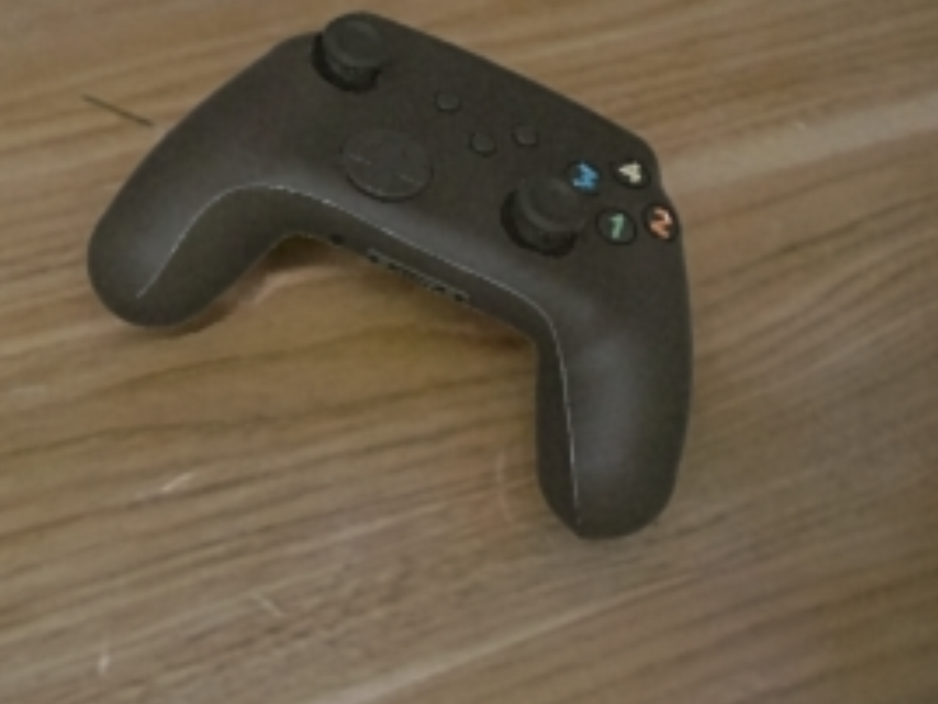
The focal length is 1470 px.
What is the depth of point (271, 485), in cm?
36.0
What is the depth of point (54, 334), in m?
0.367
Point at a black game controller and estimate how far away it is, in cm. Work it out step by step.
Location: (449, 215)
Opposite edges: (173, 126), (692, 373)
Size in the image = √((692 - 173)² + (373 - 126)²) = 575 px
Physical size ≈ 14.1 cm
Depth = focal length · physical size / size in the image = 1470 · 14.1 / 575 = 36.0 cm
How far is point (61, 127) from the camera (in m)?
0.400
